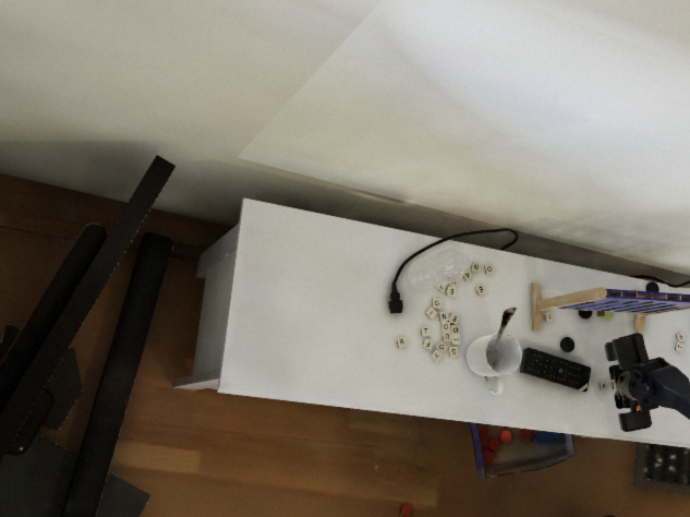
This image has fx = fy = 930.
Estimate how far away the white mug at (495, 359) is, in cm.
186.0
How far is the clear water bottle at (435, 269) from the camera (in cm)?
177.3
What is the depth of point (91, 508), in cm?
208.3
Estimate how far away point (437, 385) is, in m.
1.86
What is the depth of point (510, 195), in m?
1.79
